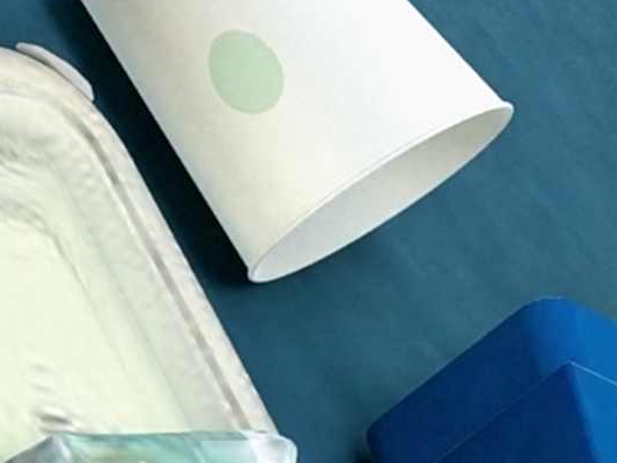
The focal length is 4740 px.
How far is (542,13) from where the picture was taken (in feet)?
4.021

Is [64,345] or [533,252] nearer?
[64,345]

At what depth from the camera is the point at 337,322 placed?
1055mm

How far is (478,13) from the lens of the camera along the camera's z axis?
1.198 m

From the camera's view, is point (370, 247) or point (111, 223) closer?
point (111, 223)

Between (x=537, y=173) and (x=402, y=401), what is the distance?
0.540ft

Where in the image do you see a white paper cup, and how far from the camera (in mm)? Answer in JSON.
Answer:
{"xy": [272, 19], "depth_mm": 1013}

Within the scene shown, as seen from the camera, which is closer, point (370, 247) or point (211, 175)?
point (211, 175)

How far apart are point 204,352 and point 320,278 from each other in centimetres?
7.3

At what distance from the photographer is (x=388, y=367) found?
1060 mm

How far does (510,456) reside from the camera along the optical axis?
985 millimetres

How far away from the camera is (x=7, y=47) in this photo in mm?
1021

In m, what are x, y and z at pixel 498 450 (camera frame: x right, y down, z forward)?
(0.040, 0.046, 0.989)

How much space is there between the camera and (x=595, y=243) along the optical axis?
3.839 ft

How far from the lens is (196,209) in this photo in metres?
1.039

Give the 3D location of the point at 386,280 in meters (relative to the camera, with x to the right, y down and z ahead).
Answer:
(0.018, 0.011, 1.082)

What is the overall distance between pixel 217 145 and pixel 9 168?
50 millimetres
